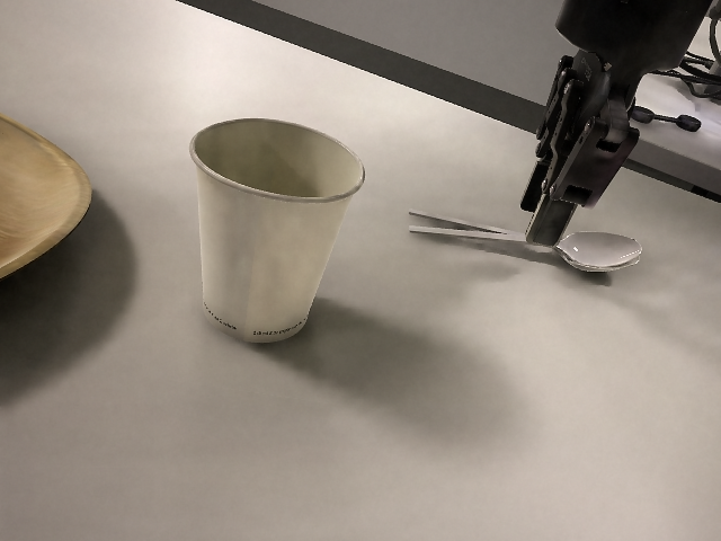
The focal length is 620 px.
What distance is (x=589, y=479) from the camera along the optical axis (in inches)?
11.18

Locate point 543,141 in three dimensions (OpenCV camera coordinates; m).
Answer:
(0.126, -0.088, 0.428)

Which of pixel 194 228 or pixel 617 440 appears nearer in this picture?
pixel 617 440

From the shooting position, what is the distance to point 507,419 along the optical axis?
0.30m

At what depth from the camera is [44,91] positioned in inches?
19.14

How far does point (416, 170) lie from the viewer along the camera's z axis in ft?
1.70

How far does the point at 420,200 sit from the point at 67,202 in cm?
24.8

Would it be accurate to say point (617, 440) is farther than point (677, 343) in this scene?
No

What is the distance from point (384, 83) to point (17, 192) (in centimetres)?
42.4

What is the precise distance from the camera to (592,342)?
1.222 ft

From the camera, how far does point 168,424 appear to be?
25.9 cm

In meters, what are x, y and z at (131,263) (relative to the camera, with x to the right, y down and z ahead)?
(-0.124, -0.004, 0.339)

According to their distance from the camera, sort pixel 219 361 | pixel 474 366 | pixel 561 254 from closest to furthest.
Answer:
pixel 219 361 → pixel 474 366 → pixel 561 254

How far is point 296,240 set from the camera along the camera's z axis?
269mm

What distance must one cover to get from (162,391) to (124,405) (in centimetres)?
1.7

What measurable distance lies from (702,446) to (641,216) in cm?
27.0

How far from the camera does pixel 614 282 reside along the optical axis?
0.44 metres

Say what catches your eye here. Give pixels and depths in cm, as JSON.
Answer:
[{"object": "white plastic spoon", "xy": [444, 220], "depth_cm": 44.8}, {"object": "white cup", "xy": [269, 174], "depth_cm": 32.3}]
